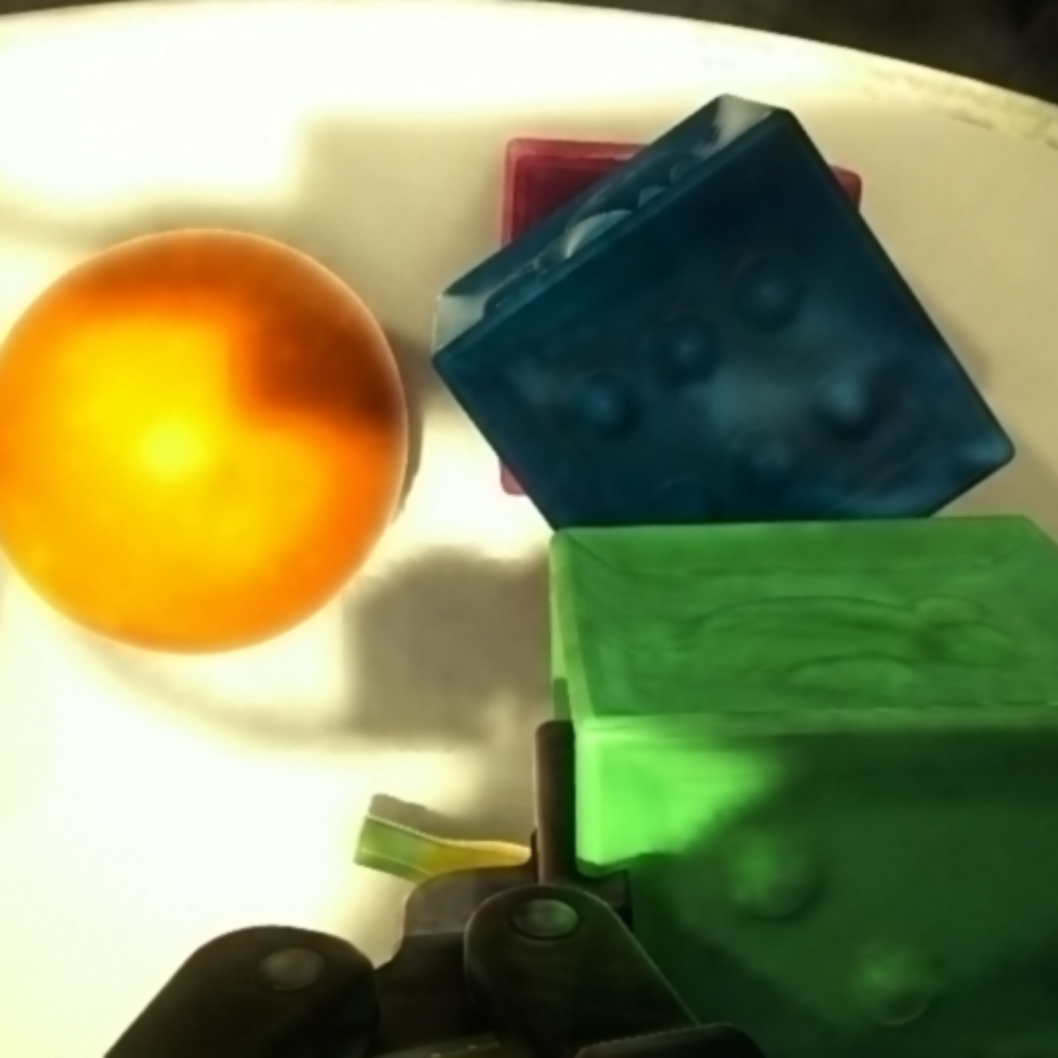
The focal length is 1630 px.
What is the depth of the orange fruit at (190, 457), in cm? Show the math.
Actual span ≈ 6.8 cm
Endpoints: (190, 229), (190, 656)
Apparent span = 656 - 229 = 427 px
Distance from the camera = focal length · actual span / apparent span = 1630 · 6.8 / 427 = 26.0 cm
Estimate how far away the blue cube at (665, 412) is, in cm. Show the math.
Actual span ≈ 5.3 cm
Endpoints: (533, 503), (891, 260)
Apparent span = √((891 - 533)² + (503 - 260)²) = 433 px
Distance from the camera = focal length · actual span / apparent span = 1630 · 5.3 / 433 = 20.0 cm
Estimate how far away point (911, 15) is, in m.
1.335
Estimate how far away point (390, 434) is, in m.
0.264
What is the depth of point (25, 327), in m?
0.253
